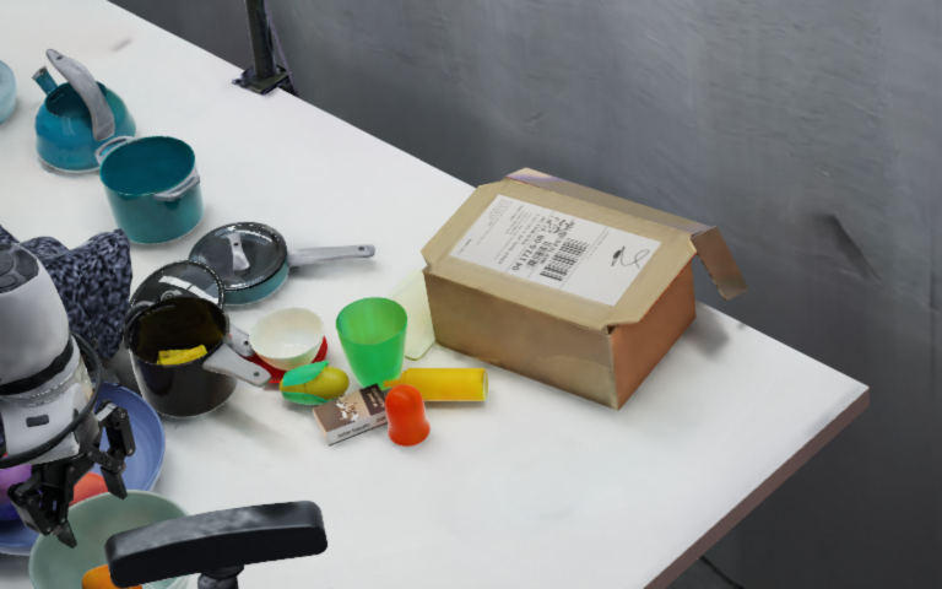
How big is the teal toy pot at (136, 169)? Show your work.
Real size ≈ 13.4 cm
Edges: (140, 137), (166, 242)
Apparent size = √((166 − 140)² + (242 − 137)²) = 108 px
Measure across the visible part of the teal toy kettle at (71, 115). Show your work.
Real size ≈ 11.7 cm
Edges: (39, 156), (99, 82)
Apparent size = √((99 − 39)² + (156 − 82)²) = 95 px
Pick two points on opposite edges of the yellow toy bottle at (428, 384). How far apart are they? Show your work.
Real size ≈ 11.2 cm
Edges: (384, 384), (487, 384)
Apparent size = 487 − 384 = 103 px
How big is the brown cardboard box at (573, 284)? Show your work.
Real size ≈ 29.0 cm
Edges: (435, 234), (688, 326)
Apparent size = √((688 − 435)² + (326 − 234)²) = 269 px
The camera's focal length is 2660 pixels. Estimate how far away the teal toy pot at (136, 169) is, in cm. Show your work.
Depth = focal length × real size ÷ apparent size = 2660 × 13.4 ÷ 108 = 330.0 cm
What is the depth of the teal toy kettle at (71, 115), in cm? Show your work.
Depth = focal length × real size ÷ apparent size = 2660 × 11.7 ÷ 95 = 327.6 cm
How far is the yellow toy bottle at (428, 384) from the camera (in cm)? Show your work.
Depth = focal length × real size ÷ apparent size = 2660 × 11.2 ÷ 103 = 289.2 cm
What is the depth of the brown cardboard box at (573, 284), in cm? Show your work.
Depth = focal length × real size ÷ apparent size = 2660 × 29.0 ÷ 269 = 286.8 cm
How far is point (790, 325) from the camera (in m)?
3.22
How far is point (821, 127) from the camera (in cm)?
298.6
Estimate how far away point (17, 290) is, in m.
2.36
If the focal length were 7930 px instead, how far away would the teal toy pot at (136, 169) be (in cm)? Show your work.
Depth = focal length × real size ÷ apparent size = 7930 × 13.4 ÷ 108 = 983.9 cm
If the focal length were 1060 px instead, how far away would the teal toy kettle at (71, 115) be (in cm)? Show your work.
Depth = focal length × real size ÷ apparent size = 1060 × 11.7 ÷ 95 = 130.5 cm
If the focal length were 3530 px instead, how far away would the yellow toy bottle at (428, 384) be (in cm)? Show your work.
Depth = focal length × real size ÷ apparent size = 3530 × 11.2 ÷ 103 = 383.8 cm
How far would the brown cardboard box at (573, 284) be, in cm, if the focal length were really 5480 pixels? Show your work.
Depth = focal length × real size ÷ apparent size = 5480 × 29.0 ÷ 269 = 590.8 cm
